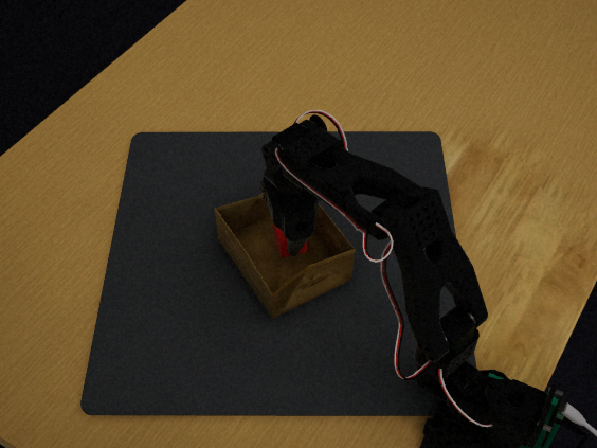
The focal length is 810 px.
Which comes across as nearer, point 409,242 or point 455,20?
point 409,242

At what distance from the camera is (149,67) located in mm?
1129

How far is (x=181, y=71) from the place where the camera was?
1.123 metres

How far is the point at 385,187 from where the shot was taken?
0.709 m

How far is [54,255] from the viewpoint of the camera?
0.918 metres

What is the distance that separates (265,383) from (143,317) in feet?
0.503

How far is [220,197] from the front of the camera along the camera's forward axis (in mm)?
970

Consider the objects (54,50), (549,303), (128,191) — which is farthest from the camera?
(54,50)

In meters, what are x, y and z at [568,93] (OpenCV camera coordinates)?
(0.363, -0.175, 1.089)

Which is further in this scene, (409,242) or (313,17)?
(313,17)

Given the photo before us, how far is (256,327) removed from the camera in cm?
85.3

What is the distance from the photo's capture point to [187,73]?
1.120m

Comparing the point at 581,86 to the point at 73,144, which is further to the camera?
the point at 581,86

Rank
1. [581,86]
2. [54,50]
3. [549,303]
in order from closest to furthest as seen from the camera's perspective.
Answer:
[549,303] → [581,86] → [54,50]

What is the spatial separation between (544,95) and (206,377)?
597mm

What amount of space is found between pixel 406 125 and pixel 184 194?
30.2 centimetres

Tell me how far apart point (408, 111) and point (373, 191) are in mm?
378

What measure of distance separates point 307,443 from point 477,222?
33.7cm

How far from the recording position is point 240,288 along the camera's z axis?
885 millimetres

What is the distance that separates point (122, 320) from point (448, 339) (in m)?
0.354

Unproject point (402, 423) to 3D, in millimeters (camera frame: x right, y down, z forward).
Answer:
(101, 192, 787)

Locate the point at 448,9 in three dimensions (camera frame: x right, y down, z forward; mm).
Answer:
(224, -321, 1212)

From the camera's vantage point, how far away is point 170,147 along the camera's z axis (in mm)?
1024
